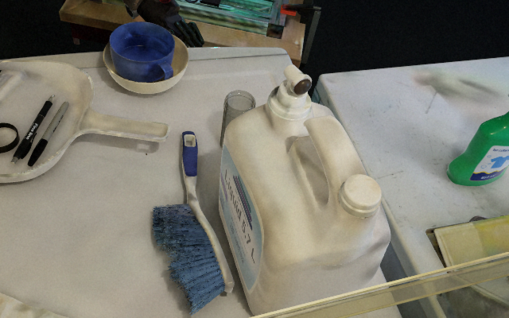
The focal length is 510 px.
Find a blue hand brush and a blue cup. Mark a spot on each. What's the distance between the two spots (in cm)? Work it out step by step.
Blue hand brush: at (187, 220), depth ≈ 69.7 cm
Blue cup: at (129, 44), depth ≈ 90.7 cm
Gap in the image plane ≈ 31.3 cm
Depth gap = 90.7 - 69.7 = 21.0 cm
Straight-line distance = √(gap in the image plane² + depth gap²) = √(31.3² + 21.0²) = 37.7 cm
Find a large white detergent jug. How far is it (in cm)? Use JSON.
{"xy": [292, 141], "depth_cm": 59.5}
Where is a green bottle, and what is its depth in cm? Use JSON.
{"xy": [491, 145], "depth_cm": 87.0}
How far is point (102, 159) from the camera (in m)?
0.79
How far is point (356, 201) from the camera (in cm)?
46.6
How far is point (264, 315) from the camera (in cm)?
36.7
